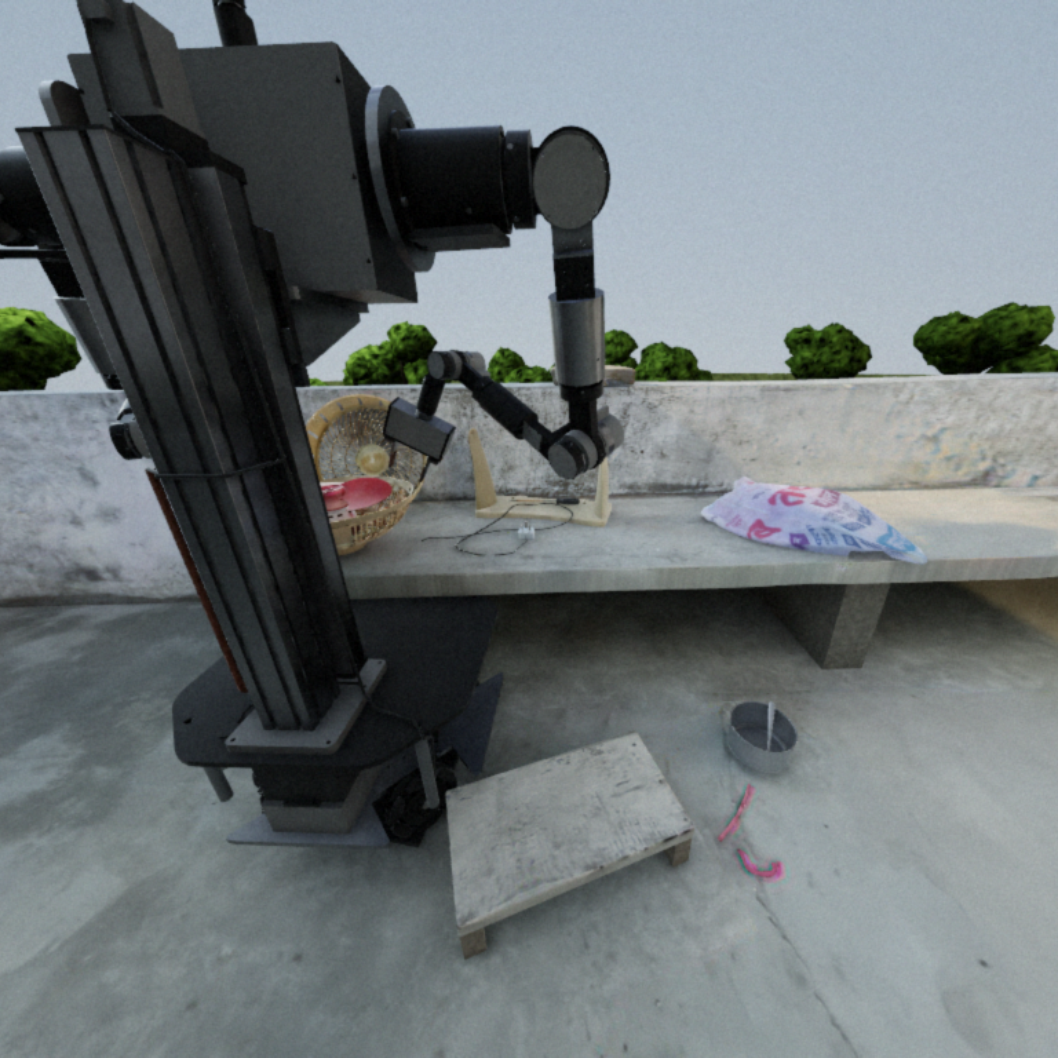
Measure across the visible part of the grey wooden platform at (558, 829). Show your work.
Real size ≈ 40.4 cm
Opposite edges: (452, 877), (666, 781)
Apparent size = √((666 - 452)² + (877 - 781)²) = 235 px
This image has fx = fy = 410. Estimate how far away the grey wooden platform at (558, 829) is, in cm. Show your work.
Distance = focal length × real size / apparent size = 410 × 40.4 / 235 = 70.5 cm
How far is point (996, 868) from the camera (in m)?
0.733
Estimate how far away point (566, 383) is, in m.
0.682
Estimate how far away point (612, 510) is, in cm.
134.9
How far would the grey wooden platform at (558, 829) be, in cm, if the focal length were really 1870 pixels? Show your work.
Distance = focal length × real size / apparent size = 1870 × 40.4 / 235 = 321.5 cm
